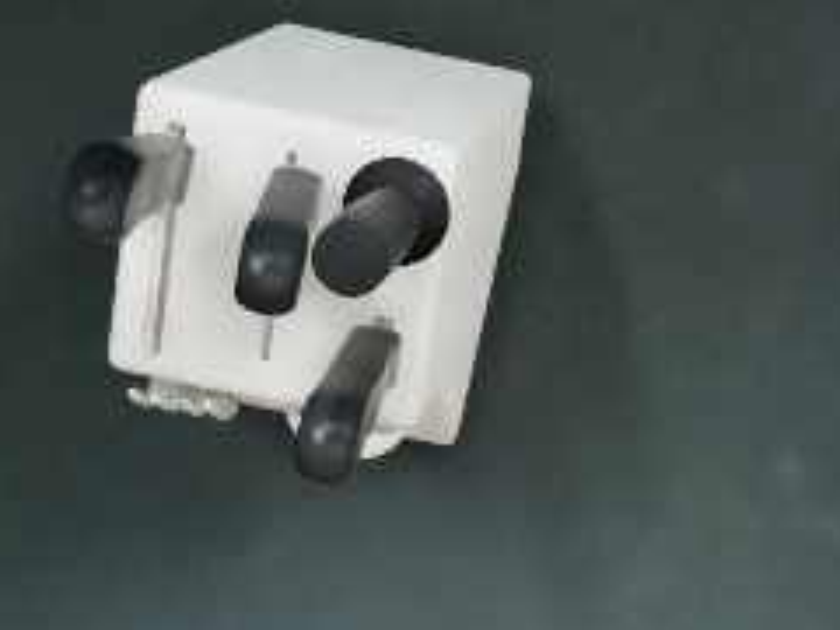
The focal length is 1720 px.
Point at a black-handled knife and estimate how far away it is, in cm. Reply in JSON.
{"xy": [155, 176], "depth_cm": 34.1}
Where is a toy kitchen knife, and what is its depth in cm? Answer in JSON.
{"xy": [274, 260], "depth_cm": 32.4}
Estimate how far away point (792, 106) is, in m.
0.52
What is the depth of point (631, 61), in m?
0.52
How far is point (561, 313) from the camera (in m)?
0.50
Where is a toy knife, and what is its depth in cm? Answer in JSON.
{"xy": [330, 428], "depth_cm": 33.5}
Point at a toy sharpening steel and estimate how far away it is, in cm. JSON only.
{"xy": [404, 225], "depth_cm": 34.1}
